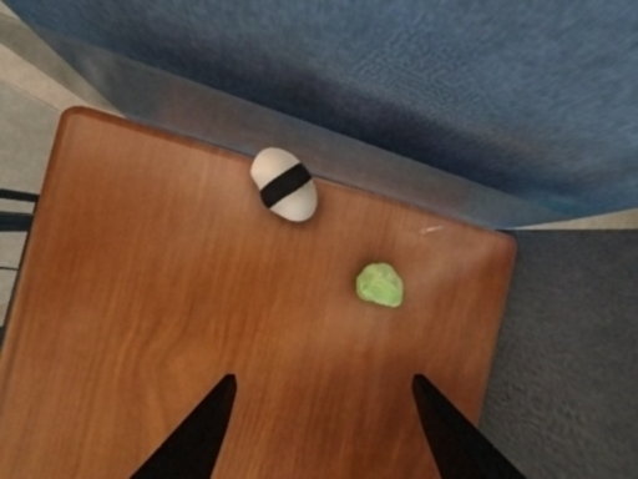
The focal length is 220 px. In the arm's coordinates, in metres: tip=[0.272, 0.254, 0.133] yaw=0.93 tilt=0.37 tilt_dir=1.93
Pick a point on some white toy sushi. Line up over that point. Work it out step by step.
White toy sushi: at (276, 192)
Going straight down, the gripper lands at: (303, 319)
Gap right in the image ≈ -0.022 m
Gap up in the image ≈ 0.098 m
Image right, in the arm's axes = (cos(yaw), sin(yaw)) = (cos(0.93), sin(0.93)) = (0.598, 0.802)
Image up, in the arm's axes = (-sin(yaw), cos(yaw)) = (-0.802, 0.598)
Move = gap right × image right + gap up × image up = -0.022 × (0.598, 0.802) + 0.098 × (-0.802, 0.598) = (-0.092, 0.041) m
Goal = tip + move = (0.272, 0.254) + (-0.092, 0.041) = (0.180, 0.295) m
Distance to move = √((-0.092)² + 0.041²) = 0.101 m
Lined up before the move (within 0.02 m)? 0.101 ≥ 0.02, so no
